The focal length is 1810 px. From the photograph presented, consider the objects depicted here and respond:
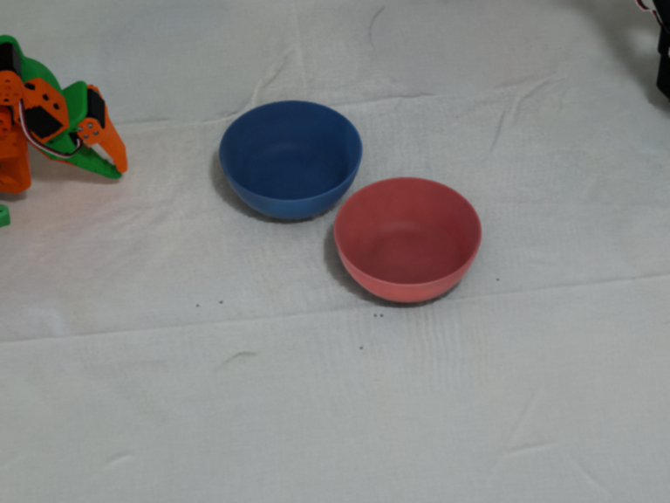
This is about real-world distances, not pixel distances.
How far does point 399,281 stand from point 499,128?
214 millimetres

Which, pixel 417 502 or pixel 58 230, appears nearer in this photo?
pixel 417 502

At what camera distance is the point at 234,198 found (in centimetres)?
162.9

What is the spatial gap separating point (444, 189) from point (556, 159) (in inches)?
5.51

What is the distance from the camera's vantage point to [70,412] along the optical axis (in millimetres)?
1470

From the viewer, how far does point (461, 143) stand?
1673 millimetres

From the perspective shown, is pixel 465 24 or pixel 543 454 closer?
pixel 543 454

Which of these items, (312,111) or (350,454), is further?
(312,111)

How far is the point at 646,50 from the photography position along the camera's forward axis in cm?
175.6

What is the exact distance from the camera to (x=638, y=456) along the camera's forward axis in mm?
1435

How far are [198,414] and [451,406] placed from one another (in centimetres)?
20.6

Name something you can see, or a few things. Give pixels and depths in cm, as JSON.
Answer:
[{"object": "blue bowl", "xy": [324, 151], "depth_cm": 165.6}, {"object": "pink bowl", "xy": [434, 230], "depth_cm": 159.1}]

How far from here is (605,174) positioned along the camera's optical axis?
5.395 ft

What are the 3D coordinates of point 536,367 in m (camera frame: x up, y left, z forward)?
(-0.096, -0.167, 1.496)

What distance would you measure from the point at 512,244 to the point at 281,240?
0.203 meters

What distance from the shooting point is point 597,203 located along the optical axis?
5.314 feet

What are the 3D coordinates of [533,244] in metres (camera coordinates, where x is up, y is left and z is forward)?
(0.006, -0.174, 1.587)

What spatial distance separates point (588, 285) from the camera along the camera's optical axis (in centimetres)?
155.5
